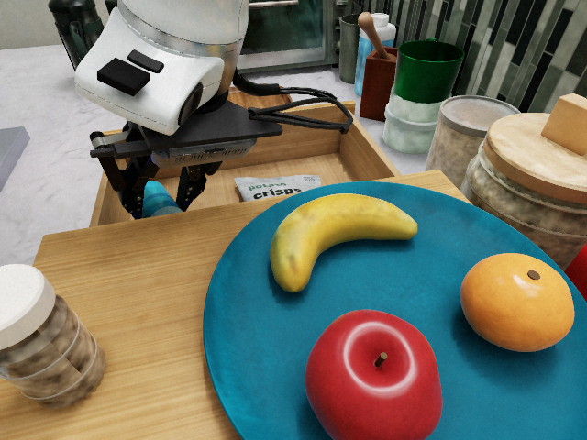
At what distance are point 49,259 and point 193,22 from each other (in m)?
0.23

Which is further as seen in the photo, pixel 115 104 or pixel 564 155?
pixel 564 155

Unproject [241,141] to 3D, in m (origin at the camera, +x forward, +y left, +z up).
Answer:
(0.296, 0.043, 0.065)

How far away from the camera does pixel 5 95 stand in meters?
0.89

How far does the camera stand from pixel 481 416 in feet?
0.68

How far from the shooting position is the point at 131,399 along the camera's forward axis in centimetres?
22.0

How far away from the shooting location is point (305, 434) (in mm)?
198

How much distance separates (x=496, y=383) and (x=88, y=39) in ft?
3.30

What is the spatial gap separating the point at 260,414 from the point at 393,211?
180 millimetres

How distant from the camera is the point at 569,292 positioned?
0.685 feet

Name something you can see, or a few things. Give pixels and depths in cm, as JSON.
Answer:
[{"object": "yellow banana", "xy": [344, 225], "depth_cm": 28.3}, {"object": "red apple", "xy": [390, 380], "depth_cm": 16.3}, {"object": "green cup", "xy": [420, 74], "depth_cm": 57.8}, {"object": "orange fruit", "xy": [532, 295], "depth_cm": 20.2}, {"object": "spice jar", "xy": [51, 371], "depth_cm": 19.2}]

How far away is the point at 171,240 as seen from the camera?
318mm

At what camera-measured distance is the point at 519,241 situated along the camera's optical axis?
28.9 centimetres

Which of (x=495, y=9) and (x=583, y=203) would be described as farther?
(x=495, y=9)

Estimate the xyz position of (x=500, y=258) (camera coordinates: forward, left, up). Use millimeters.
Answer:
(226, -130, -24)

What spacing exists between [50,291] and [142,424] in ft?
0.31

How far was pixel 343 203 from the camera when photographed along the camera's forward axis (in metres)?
0.29

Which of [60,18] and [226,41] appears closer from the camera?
[226,41]
